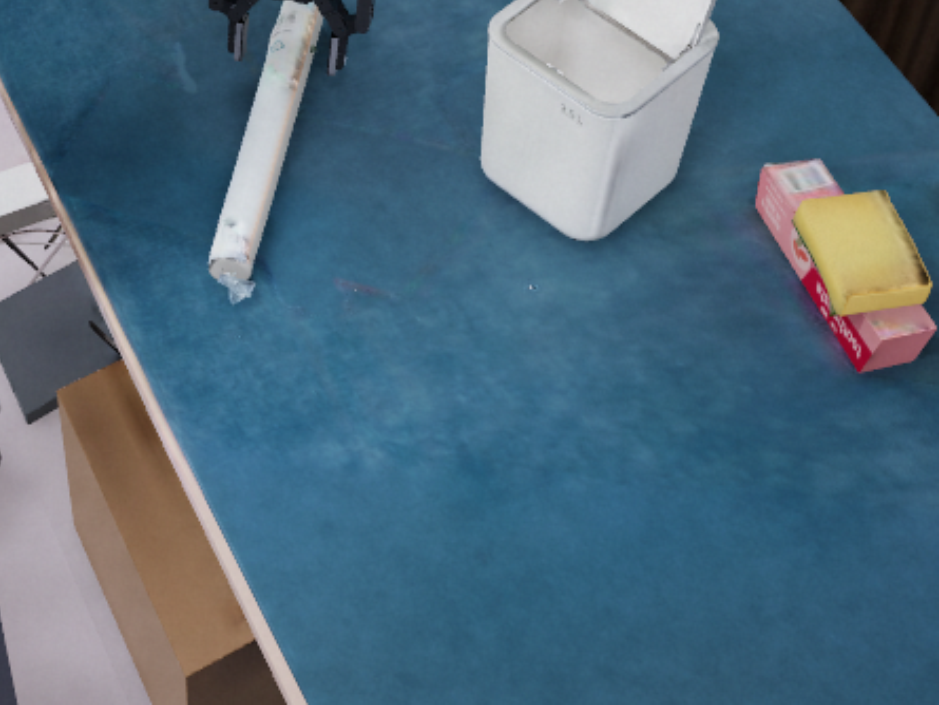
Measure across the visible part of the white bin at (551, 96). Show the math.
True span ≈ 17.5 cm
Endpoints: (489, 26), (700, 93)
Span in the image = √((700 − 489)² + (93 − 26)²) = 221 px
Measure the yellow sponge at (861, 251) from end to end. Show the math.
True span ≈ 9.7 cm
Endpoints: (839, 196), (884, 308)
Span in the image = √((884 − 839)² + (308 − 196)²) = 121 px
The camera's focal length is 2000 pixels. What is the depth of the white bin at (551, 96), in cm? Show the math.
Depth = focal length × true span ÷ span in the image = 2000 × 17.5 ÷ 221 = 158.4 cm
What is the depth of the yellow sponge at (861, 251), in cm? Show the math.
Depth = focal length × true span ÷ span in the image = 2000 × 9.7 ÷ 121 = 160.3 cm
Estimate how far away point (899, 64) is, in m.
2.157
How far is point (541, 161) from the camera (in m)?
1.581
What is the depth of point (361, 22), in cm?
166.9
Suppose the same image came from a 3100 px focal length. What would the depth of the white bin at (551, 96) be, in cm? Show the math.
Depth = focal length × true span ÷ span in the image = 3100 × 17.5 ÷ 221 = 245.5 cm
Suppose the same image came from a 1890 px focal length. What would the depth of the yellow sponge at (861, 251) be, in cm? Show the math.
Depth = focal length × true span ÷ span in the image = 1890 × 9.7 ÷ 121 = 151.5 cm
